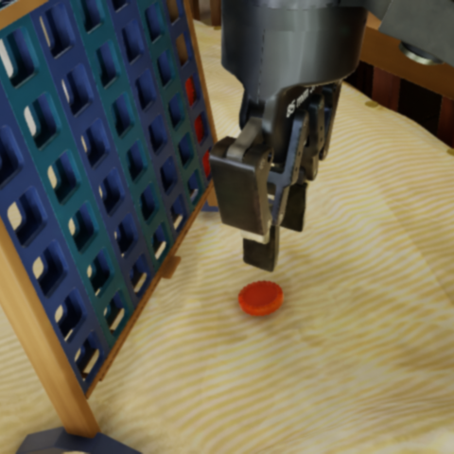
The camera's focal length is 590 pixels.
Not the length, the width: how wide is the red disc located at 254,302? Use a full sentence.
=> In reality, the red disc located at 254,302 is 32 mm wide.
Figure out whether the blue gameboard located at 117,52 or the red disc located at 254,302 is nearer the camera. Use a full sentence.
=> Checking the red disc located at 254,302 against the blue gameboard located at 117,52, the one with less depth is the blue gameboard.
